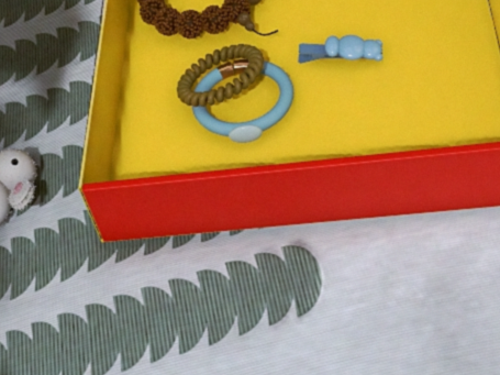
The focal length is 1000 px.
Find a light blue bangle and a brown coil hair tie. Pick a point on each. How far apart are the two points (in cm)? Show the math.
Light blue bangle: at (252, 127), depth ≈ 63.4 cm
Brown coil hair tie: at (245, 52), depth ≈ 67.4 cm
Difference in the image plane ≈ 4.8 cm
Depth difference = 67.4 − 63.4 = 4.0 cm
Distance = √(difference in the image plane² + depth difference²) = √(4.8² + 4.0²) = 6.2 cm
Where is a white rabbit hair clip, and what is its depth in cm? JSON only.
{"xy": [6, 183], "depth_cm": 64.9}
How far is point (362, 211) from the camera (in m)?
0.58
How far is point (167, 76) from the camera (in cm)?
69.8
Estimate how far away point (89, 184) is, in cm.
57.5
